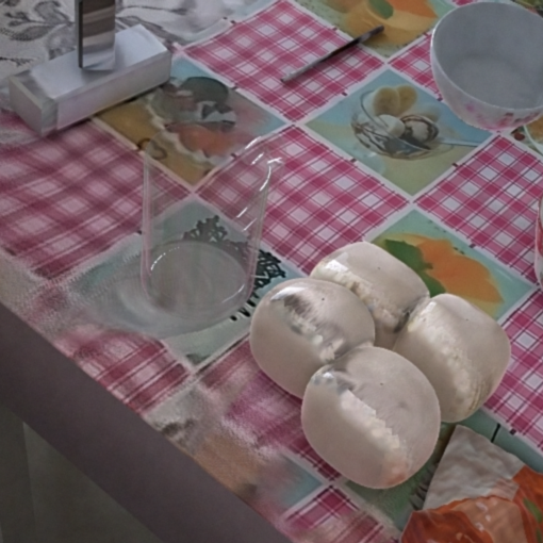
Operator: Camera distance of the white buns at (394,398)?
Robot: The depth of the white buns at (394,398) is 0.66 m.
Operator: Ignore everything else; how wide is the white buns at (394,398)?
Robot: To fit around the white buns at (394,398), the fingers should spread 0.13 m.
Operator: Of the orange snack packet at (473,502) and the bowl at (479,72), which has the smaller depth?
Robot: In the comparison between the orange snack packet at (473,502) and the bowl at (479,72), the closer to the camera is the orange snack packet.
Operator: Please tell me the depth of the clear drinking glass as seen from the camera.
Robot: From the look of it, the clear drinking glass is 0.69 m from the camera.
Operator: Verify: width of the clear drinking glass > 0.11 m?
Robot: no
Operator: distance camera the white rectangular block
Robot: From the viewpoint of this photo, the white rectangular block is 0.84 m away.
